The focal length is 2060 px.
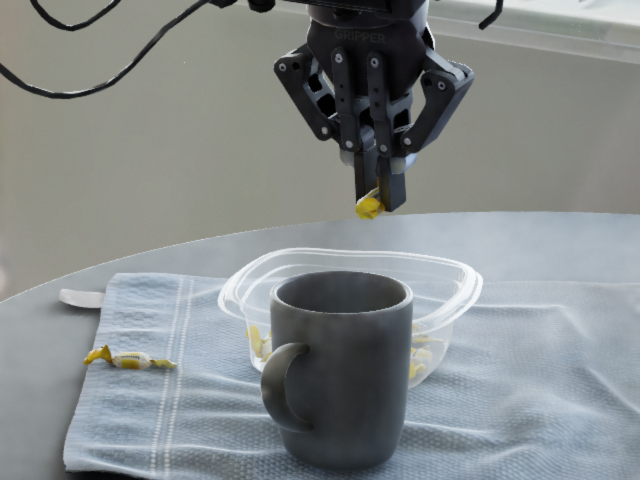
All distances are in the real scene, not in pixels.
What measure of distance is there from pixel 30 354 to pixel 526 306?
1.246 ft

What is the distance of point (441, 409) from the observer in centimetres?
137.1

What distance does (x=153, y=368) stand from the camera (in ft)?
4.677

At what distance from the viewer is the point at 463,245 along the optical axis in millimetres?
1745

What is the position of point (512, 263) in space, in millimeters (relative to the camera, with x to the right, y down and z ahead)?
(159, 19, 1699)

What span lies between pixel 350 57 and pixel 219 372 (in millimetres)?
282

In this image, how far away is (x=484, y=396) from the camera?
54.99 inches

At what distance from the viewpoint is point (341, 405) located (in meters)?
1.244

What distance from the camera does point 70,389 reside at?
139.9 centimetres

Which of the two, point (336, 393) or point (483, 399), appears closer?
point (336, 393)

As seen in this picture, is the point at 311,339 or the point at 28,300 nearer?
the point at 311,339

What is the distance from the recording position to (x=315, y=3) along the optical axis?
3.790ft

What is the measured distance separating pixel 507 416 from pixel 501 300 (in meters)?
0.257

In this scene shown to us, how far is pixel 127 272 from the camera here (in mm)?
1650

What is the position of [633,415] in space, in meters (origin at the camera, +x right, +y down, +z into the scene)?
(0.207, 0.116, 1.360)

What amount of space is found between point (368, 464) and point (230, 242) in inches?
19.74

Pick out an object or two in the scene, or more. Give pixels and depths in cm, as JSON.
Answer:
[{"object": "grey mug", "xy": [324, 375], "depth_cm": 123.9}, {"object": "sweet", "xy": [374, 207], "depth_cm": 126.8}]

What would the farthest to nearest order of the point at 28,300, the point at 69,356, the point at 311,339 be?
the point at 28,300, the point at 69,356, the point at 311,339
